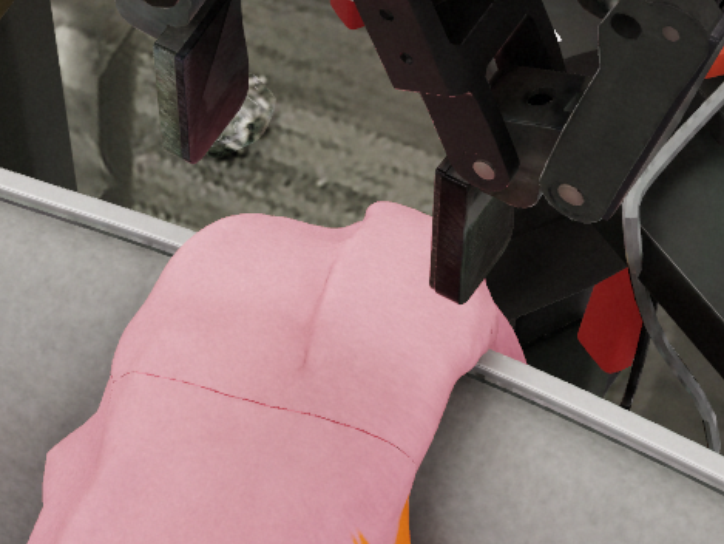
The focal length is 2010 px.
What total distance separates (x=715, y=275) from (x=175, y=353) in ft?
0.835

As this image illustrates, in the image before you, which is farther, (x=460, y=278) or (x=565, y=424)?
(x=565, y=424)

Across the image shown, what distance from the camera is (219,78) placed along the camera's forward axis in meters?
0.382

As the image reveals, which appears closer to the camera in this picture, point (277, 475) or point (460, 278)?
point (460, 278)

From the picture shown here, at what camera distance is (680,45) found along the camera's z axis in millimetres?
285

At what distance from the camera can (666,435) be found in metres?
0.436

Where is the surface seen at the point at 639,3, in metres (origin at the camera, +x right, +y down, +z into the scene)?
(0.039, -0.038, 0.284)

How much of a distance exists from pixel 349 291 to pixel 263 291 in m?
0.018

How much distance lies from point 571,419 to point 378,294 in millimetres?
53

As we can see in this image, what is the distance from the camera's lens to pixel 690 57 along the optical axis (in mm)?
286

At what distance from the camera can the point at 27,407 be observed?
453 millimetres

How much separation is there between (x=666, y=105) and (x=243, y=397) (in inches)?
5.38

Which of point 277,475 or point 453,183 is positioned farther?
point 277,475

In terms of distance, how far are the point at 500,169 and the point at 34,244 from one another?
15.8 cm

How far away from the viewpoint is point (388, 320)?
0.416 metres

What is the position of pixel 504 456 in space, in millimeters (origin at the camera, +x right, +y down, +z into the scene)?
(30, 39, 429)

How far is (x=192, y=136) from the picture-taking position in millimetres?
383

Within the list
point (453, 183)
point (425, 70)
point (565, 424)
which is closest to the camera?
point (425, 70)

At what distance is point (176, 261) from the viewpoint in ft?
1.383

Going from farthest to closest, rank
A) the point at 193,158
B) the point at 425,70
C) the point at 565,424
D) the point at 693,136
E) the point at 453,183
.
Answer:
the point at 693,136, the point at 565,424, the point at 193,158, the point at 453,183, the point at 425,70

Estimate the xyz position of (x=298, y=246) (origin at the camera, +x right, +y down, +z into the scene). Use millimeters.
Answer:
(-14, -6, 434)

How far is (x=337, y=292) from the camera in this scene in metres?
0.418

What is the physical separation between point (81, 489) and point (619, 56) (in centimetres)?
16.9
